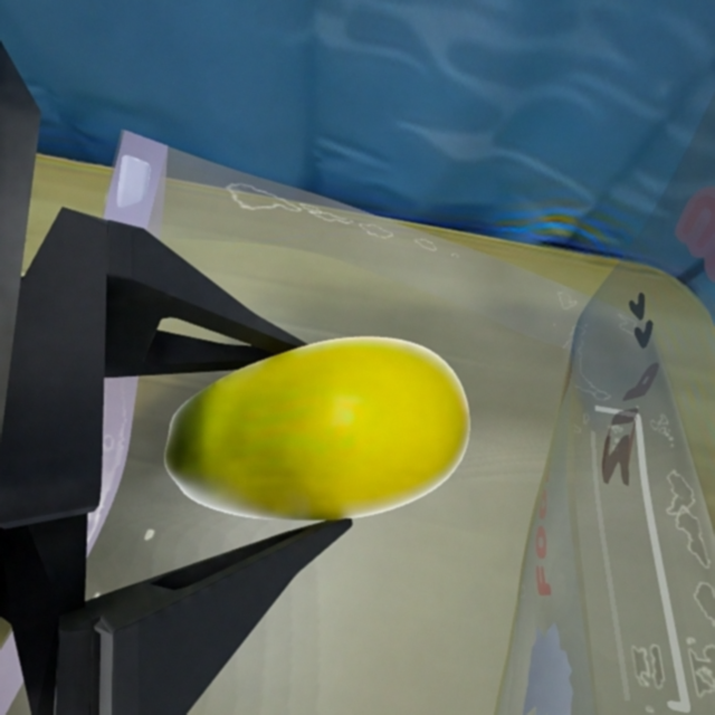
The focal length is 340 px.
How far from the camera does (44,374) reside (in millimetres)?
69

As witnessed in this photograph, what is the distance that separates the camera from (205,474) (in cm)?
11.2

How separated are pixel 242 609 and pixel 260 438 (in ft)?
0.143

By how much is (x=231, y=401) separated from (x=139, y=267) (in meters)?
0.048

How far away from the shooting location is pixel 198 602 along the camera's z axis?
2.69 inches

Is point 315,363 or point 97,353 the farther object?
point 315,363

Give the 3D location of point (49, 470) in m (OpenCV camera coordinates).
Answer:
(-0.056, 0.021, 0.062)

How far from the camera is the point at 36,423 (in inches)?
2.55

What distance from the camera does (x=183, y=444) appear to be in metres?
0.116

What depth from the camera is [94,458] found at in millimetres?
67

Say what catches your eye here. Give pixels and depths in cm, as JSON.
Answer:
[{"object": "yellow papaya", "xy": [326, 416], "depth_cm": 10.5}]

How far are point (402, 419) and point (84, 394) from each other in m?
0.079

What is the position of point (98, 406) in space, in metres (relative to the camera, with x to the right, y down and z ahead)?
(-0.053, 0.010, 0.071)

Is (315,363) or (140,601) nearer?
(140,601)

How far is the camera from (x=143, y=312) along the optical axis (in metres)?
0.099

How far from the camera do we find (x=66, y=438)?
2.61 inches

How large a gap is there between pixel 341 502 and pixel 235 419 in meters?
0.043
